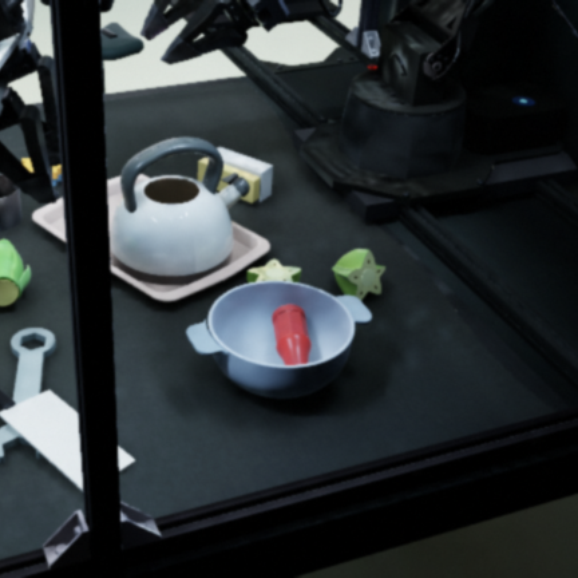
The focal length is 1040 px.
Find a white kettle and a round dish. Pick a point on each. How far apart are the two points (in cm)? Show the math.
White kettle: at (177, 242), depth ≈ 96.6 cm
Round dish: at (250, 336), depth ≈ 90.5 cm
Gap in the image plane ≈ 10.6 cm
Depth gap = 96.6 - 90.5 = 6.1 cm
Total distance = √(gap in the image plane² + depth gap²) = √(10.6² + 6.1²) = 12.2 cm
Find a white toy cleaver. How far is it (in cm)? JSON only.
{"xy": [39, 416], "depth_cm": 81.7}
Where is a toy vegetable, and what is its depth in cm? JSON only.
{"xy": [2, 258], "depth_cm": 94.6}
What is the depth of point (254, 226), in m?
1.082
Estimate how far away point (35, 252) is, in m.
1.036
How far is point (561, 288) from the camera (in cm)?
99.8
